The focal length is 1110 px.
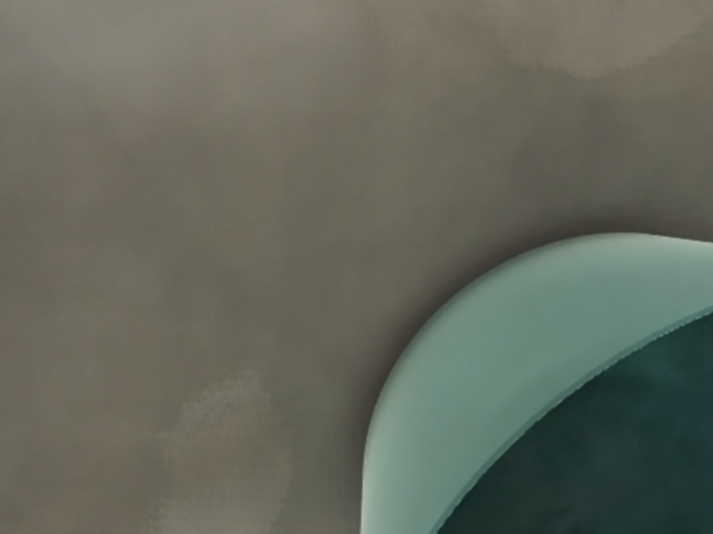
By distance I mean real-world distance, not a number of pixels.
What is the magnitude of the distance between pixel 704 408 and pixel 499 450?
7.9 centimetres

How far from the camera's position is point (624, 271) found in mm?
120

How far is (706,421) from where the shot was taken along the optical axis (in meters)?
0.162

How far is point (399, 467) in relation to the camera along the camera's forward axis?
120 mm

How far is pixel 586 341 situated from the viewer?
0.331ft

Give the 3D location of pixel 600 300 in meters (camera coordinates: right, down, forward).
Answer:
(0.025, 0.003, 0.111)

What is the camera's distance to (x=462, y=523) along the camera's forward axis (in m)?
0.159

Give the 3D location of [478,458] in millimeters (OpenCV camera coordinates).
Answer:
(11, 17, 96)

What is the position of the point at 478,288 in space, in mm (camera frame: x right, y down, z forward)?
(16, 3, 148)

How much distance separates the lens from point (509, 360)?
112 mm

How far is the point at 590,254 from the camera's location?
0.447 feet

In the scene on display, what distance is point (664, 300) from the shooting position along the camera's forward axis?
0.331 ft

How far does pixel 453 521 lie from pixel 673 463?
35 millimetres

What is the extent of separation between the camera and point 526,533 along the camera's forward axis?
162mm
